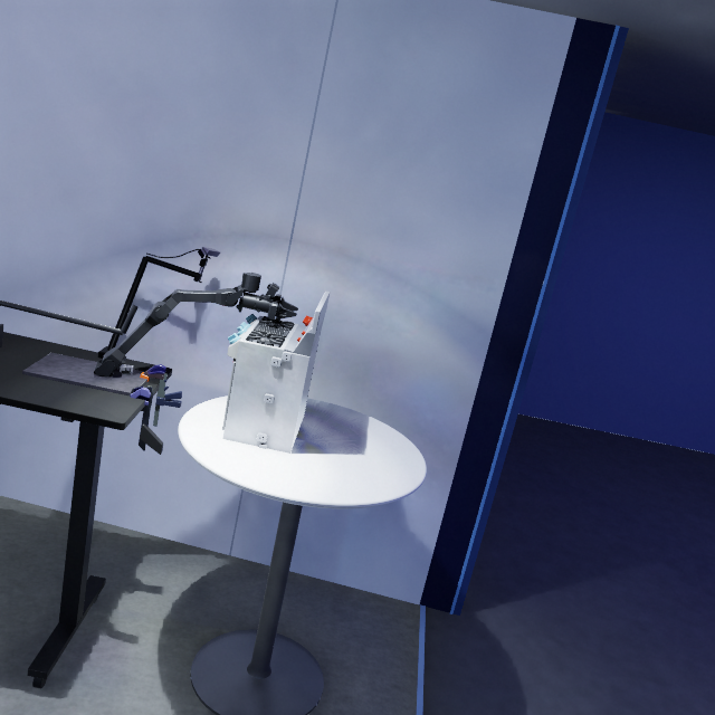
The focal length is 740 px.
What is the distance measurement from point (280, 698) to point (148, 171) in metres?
2.30

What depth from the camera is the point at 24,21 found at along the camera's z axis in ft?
10.50

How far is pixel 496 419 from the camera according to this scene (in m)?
3.38

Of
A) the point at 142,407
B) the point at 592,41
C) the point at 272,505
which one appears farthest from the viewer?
the point at 272,505

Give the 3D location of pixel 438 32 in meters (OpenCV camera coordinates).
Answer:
(0.329, -1.320, 2.992)

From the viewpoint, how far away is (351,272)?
3.29 meters

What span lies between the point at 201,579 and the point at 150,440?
118.6 centimetres

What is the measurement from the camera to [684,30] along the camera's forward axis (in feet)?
9.00

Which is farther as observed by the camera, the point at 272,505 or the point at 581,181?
the point at 272,505

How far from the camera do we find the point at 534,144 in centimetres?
305.3

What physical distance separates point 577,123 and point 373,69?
866 millimetres

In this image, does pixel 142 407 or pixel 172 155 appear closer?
pixel 142 407

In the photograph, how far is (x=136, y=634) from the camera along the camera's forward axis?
3.07 m

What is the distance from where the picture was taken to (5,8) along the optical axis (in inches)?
125.87

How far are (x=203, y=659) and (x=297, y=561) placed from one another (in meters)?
0.81

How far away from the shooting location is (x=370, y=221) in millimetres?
3225

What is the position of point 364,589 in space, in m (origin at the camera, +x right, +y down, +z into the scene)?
(0.037, 1.166, 3.700)
